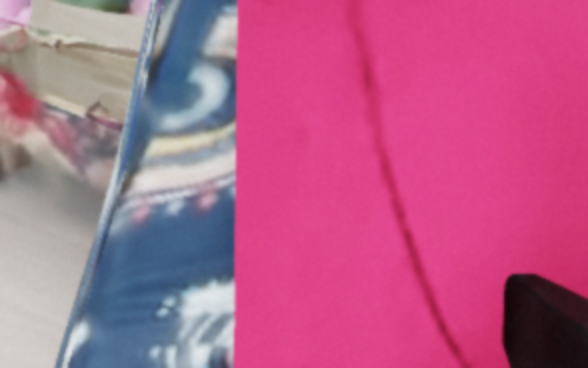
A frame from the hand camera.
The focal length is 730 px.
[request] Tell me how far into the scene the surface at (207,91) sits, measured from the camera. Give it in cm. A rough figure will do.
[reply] 12 cm or so.
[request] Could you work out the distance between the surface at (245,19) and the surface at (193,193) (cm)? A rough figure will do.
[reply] roughly 3 cm
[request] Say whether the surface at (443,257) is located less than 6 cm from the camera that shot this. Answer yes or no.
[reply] no
